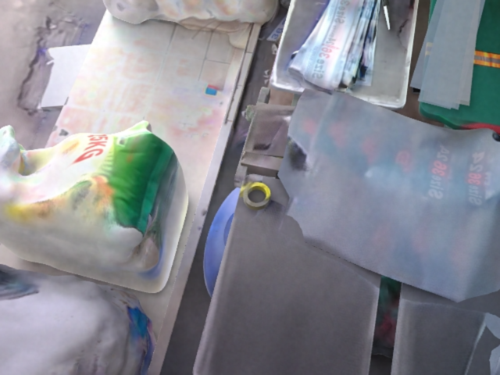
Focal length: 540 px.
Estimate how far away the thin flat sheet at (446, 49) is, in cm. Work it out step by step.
True span ≈ 9.5 cm
Endpoints: (433, 47), (464, 53)
Span in pixels = sqrt((464 - 433)^2 + (53 - 47)^2) = 32 px
Distance = focal length * true span / span in pixels = 540 * 9.5 / 32 = 160.3 cm
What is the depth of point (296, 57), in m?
1.634
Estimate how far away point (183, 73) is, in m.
2.732
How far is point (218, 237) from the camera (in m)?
1.853
